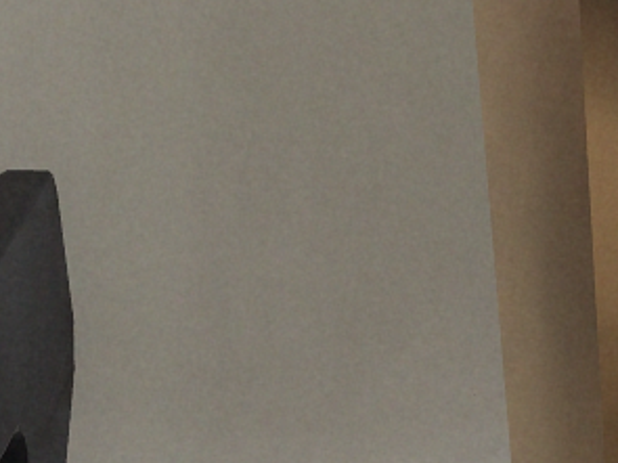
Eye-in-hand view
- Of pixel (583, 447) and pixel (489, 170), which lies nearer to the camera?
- Pixel (583, 447).
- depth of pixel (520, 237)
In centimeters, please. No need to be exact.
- 9 centimeters.
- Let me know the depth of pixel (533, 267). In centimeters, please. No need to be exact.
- 8 centimeters.
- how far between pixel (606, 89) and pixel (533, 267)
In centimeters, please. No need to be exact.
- 2 centimeters.
